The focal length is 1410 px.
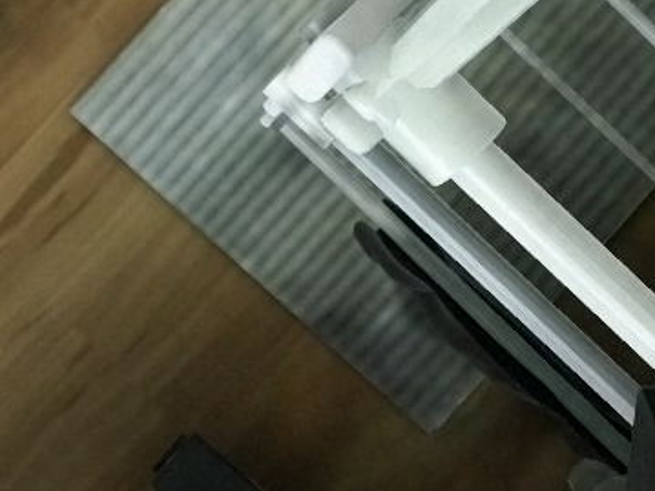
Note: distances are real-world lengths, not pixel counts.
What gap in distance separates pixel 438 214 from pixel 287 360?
72.2 cm

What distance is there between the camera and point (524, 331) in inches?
39.72

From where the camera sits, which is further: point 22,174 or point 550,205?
point 22,174

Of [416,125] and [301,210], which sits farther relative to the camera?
[301,210]

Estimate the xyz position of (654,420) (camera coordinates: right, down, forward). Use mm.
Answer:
(32, 17, 141)

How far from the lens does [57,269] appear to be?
1.337 meters

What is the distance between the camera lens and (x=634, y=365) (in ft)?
4.458

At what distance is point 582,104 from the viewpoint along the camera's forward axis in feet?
3.803

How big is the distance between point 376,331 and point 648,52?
36.7 centimetres

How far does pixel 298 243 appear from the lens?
1.335 m

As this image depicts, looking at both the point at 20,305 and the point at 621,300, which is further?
the point at 20,305

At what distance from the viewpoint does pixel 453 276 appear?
0.986 m

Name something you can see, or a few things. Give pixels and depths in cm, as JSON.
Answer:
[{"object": "dark cloth", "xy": [385, 252], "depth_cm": 104.5}, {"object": "white drying rack", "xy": [436, 110], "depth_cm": 29.3}]

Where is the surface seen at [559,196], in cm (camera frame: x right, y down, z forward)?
(21.8, -4.7, 133.7)

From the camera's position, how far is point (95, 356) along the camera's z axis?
1.342 meters

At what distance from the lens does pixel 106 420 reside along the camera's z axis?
1.346 metres

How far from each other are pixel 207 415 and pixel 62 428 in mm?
138
